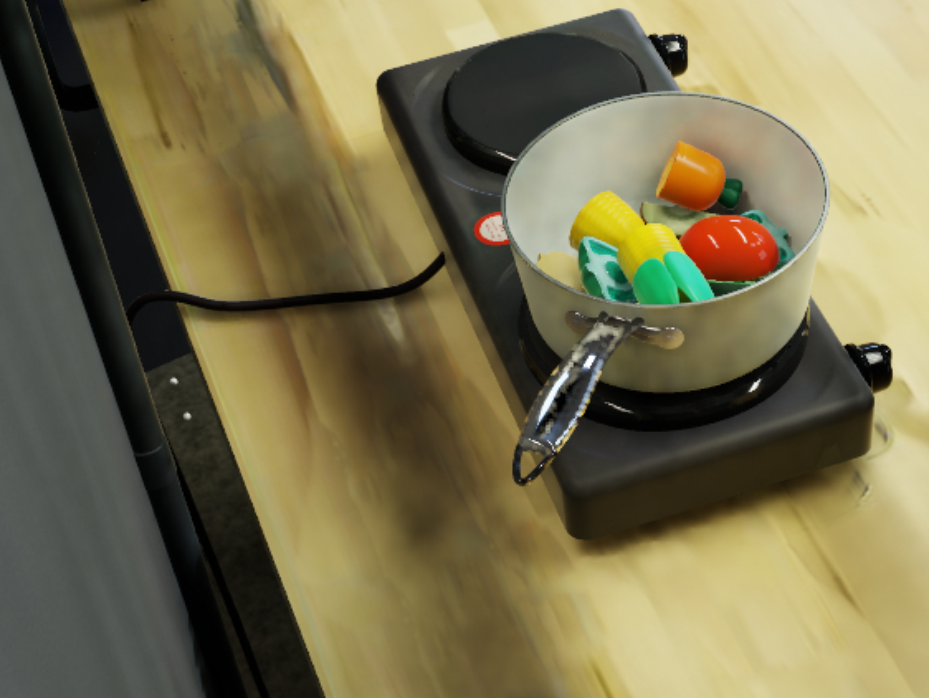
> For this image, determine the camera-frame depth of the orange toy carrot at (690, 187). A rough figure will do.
1.2 m.
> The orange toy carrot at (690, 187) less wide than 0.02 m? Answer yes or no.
No.
